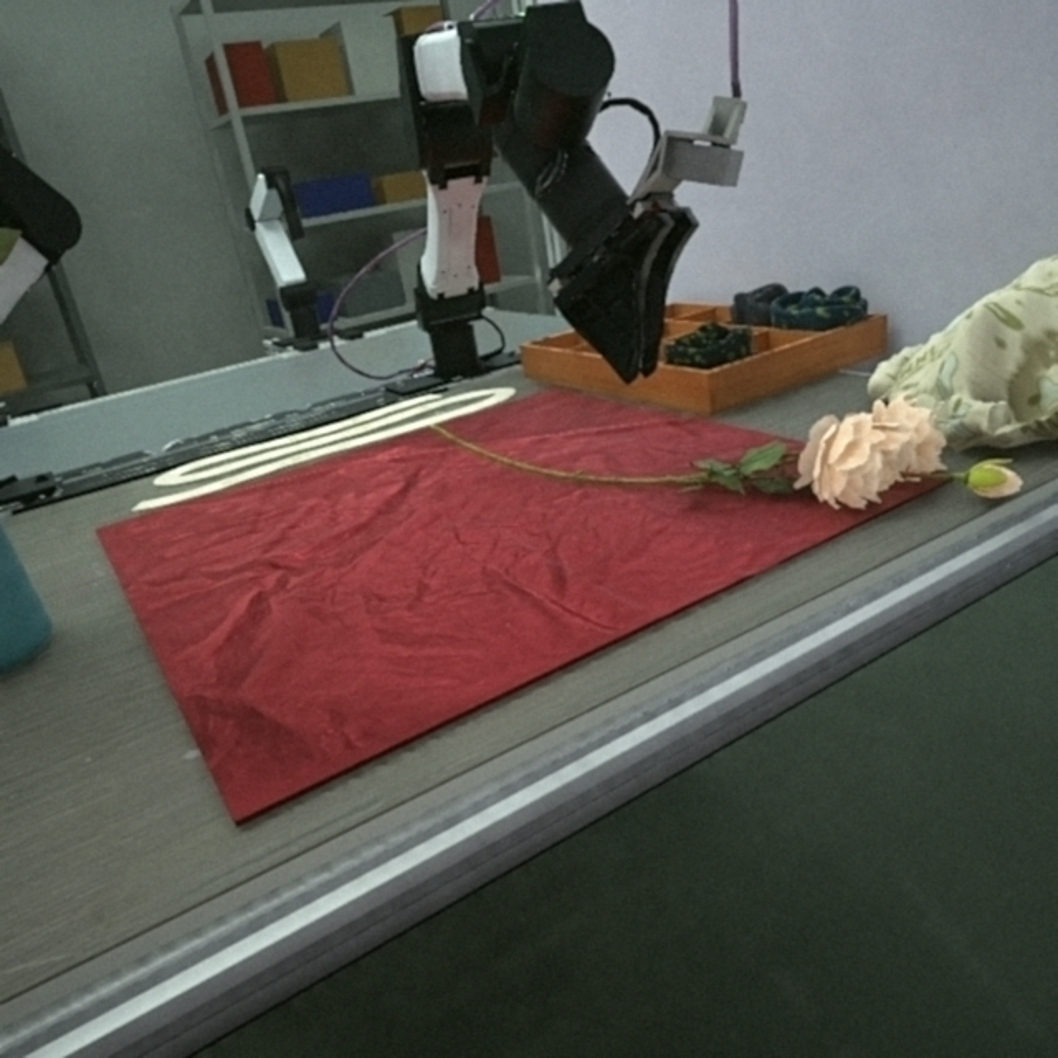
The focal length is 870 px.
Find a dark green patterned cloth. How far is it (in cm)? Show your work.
Position in the image: (693, 354)
Edge pixels: (663, 346), (752, 346)
Apparent span = 752 - 663 = 89 px
Real span ≈ 8.7 cm
Distance from the camera = focal length · real span / apparent span = 870 · 8.7 / 89 = 85.0 cm
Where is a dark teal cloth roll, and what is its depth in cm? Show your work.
Position in the image: (825, 311)
Edge pixels: (770, 309), (867, 309)
Apparent span = 867 - 770 = 97 px
Real span ≈ 10.0 cm
Distance from the camera = focal length · real span / apparent span = 870 · 10.0 / 97 = 89.7 cm
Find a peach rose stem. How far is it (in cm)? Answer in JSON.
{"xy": [848, 475], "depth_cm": 57.6}
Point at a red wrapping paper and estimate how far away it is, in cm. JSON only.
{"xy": [296, 683], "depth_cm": 49.7}
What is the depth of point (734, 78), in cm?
59.6
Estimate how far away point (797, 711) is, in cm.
163.2
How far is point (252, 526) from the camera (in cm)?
75.1
